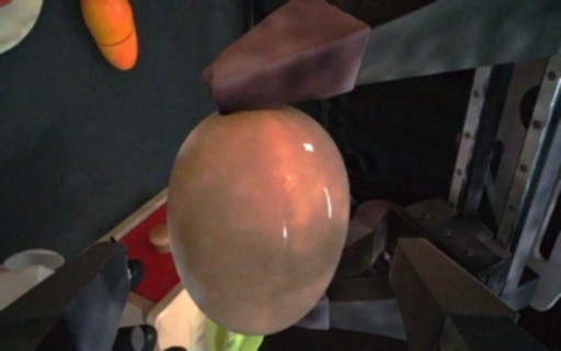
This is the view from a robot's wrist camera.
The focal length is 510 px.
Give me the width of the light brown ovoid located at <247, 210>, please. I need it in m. 0.039 metres.
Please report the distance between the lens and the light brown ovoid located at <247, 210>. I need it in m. 0.098 metres.
